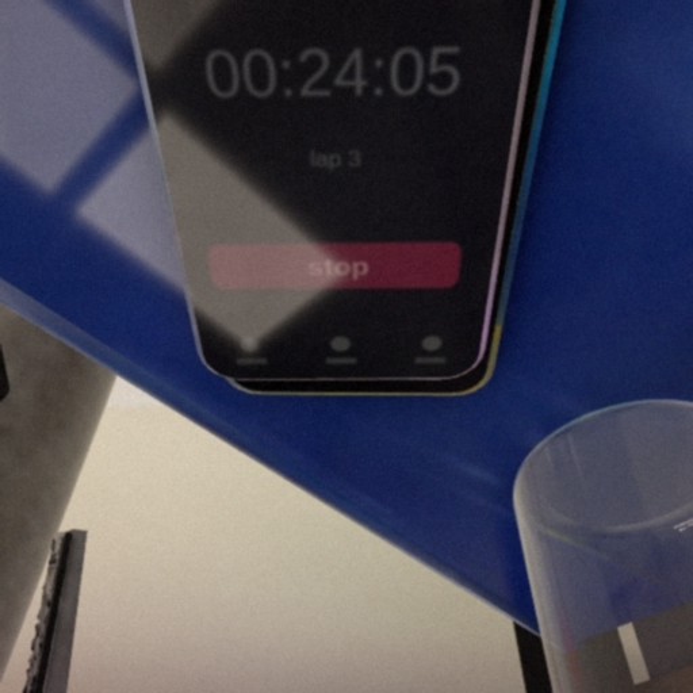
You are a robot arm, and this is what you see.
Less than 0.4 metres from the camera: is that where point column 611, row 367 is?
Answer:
yes
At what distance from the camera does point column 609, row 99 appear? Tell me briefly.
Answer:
The z-distance from the camera to point column 609, row 99 is 16 centimetres.
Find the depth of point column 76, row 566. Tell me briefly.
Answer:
Point column 76, row 566 lies at roughly 20 centimetres from the camera.
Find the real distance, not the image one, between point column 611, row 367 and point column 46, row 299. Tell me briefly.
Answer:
From point column 611, row 367 to point column 46, row 299 it is 17 centimetres.
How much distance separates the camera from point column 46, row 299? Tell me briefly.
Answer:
The camera is separated from point column 46, row 299 by 20 centimetres.
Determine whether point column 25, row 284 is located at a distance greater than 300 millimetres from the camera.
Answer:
no
